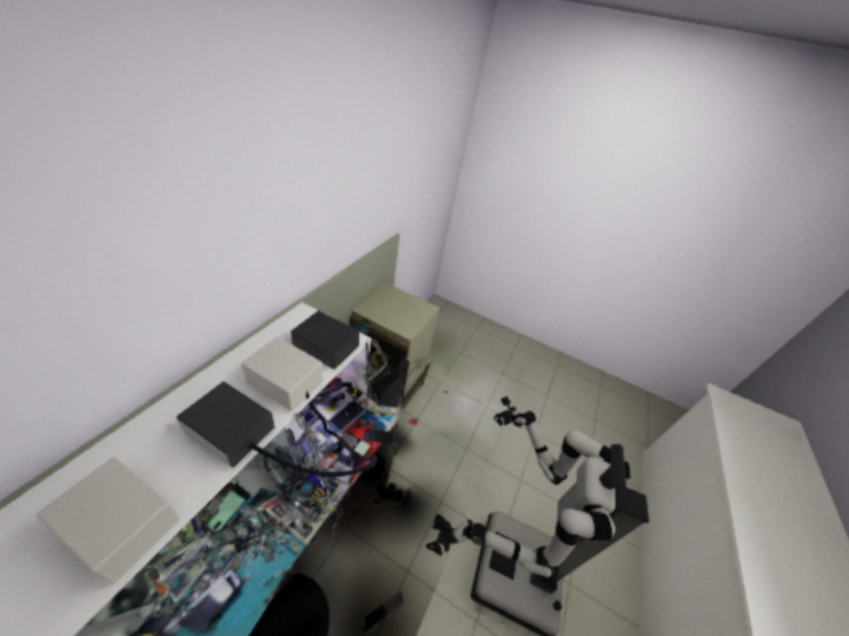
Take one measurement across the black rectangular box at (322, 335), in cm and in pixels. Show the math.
Physical size ≈ 27.3 cm
Endpoints: (301, 323), (351, 353)
Size in pixels = √((351 - 301)² + (353 - 323)²) = 58 px
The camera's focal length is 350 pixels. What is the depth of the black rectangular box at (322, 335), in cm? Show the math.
Depth = focal length · physical size / size in pixels = 350 · 27.3 / 58 = 164.7 cm
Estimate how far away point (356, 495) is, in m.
2.398
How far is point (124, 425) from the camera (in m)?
1.268
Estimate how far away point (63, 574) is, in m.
0.947
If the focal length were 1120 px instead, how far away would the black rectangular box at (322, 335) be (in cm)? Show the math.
Depth = focal length · physical size / size in pixels = 1120 · 27.3 / 58 = 527.2 cm
